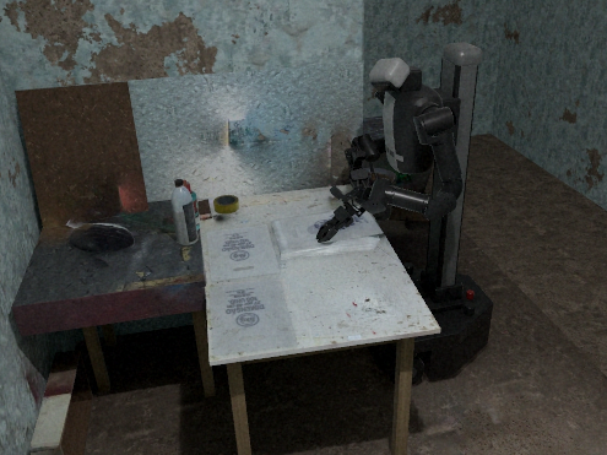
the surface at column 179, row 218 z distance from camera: 2.51 m
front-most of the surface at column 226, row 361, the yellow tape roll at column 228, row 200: the surface at column 226, row 361
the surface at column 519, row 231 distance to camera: 4.14 m
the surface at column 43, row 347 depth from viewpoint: 2.68 m
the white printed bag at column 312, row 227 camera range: 2.66 m
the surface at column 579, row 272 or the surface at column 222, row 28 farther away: the surface at column 579, row 272
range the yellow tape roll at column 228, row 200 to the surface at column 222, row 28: 0.79 m
